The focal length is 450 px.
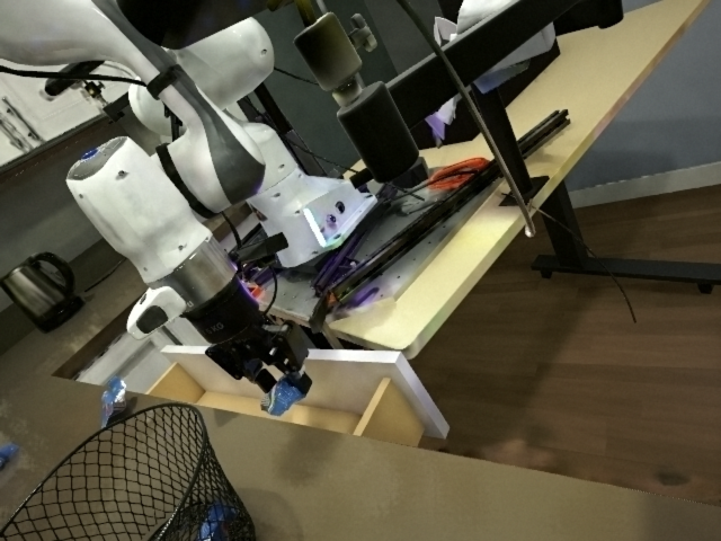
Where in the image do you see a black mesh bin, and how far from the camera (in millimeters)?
(170,522), 268 millimeters

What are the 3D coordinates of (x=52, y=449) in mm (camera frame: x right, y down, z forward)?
(-479, 278, 698)

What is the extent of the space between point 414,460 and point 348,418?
33.5 cm

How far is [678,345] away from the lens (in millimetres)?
1357

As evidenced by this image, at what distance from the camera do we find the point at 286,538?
0.355 m

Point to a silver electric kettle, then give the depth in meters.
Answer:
(17,284), 1.286 meters

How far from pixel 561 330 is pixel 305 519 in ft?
4.865

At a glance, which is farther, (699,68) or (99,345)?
(699,68)

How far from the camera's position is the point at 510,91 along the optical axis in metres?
1.071

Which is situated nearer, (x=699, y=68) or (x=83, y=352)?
(x=83, y=352)

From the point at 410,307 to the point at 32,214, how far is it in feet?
5.079

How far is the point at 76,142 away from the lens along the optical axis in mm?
1674

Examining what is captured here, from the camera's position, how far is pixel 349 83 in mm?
247

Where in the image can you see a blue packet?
[286,391]

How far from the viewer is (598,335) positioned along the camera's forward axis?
5.020 ft

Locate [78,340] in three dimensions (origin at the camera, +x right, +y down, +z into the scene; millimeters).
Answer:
(-707, 176, 1123)

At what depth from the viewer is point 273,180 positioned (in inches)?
29.07

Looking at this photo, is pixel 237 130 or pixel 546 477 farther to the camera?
pixel 237 130

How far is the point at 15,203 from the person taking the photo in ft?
4.990

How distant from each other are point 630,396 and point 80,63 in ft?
5.507
